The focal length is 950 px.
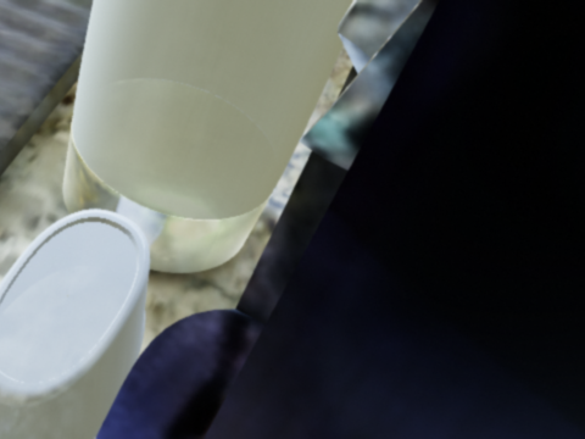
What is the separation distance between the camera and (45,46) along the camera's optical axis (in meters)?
0.39

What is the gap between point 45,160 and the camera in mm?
373

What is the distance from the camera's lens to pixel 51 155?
1.233ft

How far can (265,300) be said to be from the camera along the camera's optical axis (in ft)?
1.04

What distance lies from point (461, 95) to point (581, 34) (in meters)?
0.02

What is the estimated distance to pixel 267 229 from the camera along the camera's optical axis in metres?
0.39

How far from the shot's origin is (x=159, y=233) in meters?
0.33

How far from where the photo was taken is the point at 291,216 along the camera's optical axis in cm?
29.4

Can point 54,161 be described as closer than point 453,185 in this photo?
No

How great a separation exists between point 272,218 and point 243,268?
35 millimetres

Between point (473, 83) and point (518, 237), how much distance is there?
0.92 inches

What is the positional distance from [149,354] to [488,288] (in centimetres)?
17.6

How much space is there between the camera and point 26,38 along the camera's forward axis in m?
0.39

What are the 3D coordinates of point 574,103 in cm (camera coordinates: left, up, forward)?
(-3.6, 1.5, 12.1)

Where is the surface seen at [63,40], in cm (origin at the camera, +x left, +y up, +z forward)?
(9.6, 7.5, 39.8)

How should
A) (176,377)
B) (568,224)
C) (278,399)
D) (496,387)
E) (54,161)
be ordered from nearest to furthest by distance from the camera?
(568,224), (496,387), (278,399), (176,377), (54,161)

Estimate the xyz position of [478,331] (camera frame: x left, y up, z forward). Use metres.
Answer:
(-0.028, -0.017, 0.146)

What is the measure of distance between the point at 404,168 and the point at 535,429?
0.05m

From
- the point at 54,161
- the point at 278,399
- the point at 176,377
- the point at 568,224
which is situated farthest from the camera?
the point at 54,161

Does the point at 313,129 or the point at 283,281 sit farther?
the point at 283,281

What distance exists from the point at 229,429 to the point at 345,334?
39 mm

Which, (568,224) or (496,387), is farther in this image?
(496,387)

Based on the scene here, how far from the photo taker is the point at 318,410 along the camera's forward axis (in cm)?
16.8
